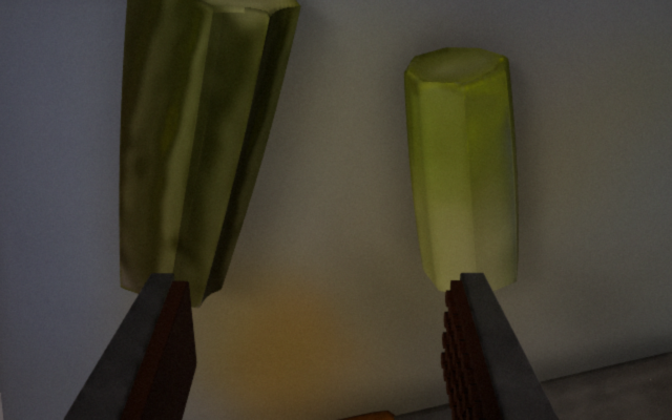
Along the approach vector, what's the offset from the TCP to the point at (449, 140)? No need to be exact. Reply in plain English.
5 cm along the approach axis.
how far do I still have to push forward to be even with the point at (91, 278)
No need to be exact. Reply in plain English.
8 cm in the pointing direction.
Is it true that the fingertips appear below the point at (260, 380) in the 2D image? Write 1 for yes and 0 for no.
0.
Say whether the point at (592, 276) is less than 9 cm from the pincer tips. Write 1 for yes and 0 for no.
0
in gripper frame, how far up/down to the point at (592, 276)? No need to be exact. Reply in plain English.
For the arm to point straight at the point at (592, 276), its up/down shift in gripper coordinates is 4 cm down.
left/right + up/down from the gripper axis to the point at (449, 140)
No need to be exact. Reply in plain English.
Shift 3 cm right and 2 cm up.
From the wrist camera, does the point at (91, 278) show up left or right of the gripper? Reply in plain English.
Hmm, left.
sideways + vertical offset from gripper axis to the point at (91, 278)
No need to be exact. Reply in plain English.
The gripper should go 7 cm left and 4 cm down.
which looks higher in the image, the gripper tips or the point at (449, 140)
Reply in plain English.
The point at (449, 140) is higher in the image.
